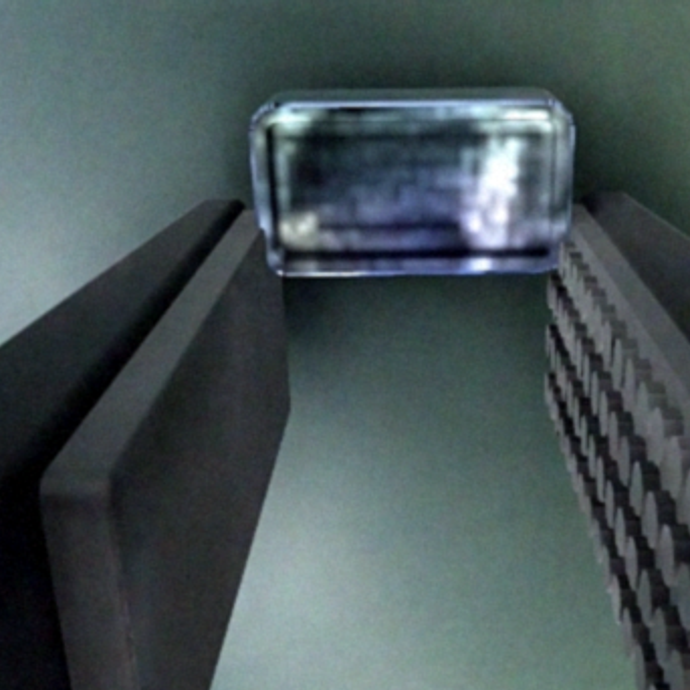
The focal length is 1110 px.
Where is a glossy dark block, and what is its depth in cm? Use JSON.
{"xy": [376, 210], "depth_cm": 9.5}
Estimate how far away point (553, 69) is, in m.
0.107
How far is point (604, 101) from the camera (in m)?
0.108
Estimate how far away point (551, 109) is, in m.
0.091
